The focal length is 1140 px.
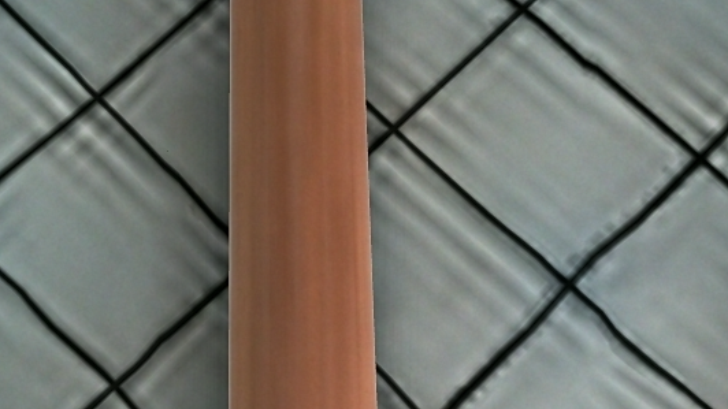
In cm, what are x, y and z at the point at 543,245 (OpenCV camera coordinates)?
(3.5, 0.8, 22.7)

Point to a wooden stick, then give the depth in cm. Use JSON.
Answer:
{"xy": [285, 389], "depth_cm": 19.0}

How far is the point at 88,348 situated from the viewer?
21.7 cm

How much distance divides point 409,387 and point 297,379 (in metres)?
0.034

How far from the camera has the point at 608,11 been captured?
24.4 centimetres

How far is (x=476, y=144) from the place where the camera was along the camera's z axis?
0.233 metres

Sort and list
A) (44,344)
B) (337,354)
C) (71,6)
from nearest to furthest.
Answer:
(337,354) < (44,344) < (71,6)

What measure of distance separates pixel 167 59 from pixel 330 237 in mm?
63

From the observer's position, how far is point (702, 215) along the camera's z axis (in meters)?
0.230

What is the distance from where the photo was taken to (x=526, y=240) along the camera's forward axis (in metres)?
0.227

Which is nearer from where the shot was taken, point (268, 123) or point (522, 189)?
point (268, 123)

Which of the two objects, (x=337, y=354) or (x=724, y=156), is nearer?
(x=337, y=354)

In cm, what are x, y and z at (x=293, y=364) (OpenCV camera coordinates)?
(-1.2, 2.7, 19.1)

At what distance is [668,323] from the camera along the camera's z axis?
22.2 centimetres

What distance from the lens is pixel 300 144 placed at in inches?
8.01

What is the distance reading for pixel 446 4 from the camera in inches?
9.57

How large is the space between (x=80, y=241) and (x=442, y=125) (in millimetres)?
77

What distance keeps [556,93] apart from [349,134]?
0.052 metres
